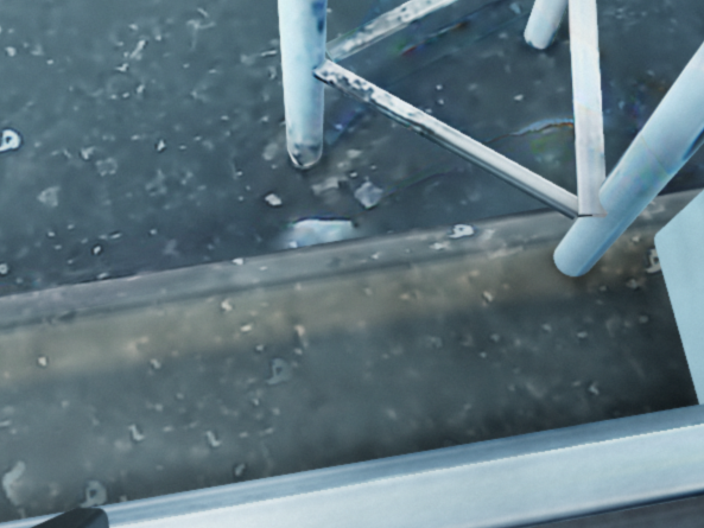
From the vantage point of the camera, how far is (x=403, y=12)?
996 mm

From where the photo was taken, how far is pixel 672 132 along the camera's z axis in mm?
734

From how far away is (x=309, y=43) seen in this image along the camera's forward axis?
0.894 m

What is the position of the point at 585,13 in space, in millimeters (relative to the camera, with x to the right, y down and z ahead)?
(278, -296, 988)

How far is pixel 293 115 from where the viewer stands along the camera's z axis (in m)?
1.054

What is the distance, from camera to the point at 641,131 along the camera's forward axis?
0.789 m

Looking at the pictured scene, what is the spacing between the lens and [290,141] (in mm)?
1138

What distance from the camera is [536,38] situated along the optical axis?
4.061 feet

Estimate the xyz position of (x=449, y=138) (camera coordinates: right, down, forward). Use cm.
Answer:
(11.1, -14.2, 93.2)

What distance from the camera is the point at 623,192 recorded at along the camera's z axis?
2.811 ft

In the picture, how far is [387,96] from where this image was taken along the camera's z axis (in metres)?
0.943

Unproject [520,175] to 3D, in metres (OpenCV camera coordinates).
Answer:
(0.191, -0.099, 0.924)
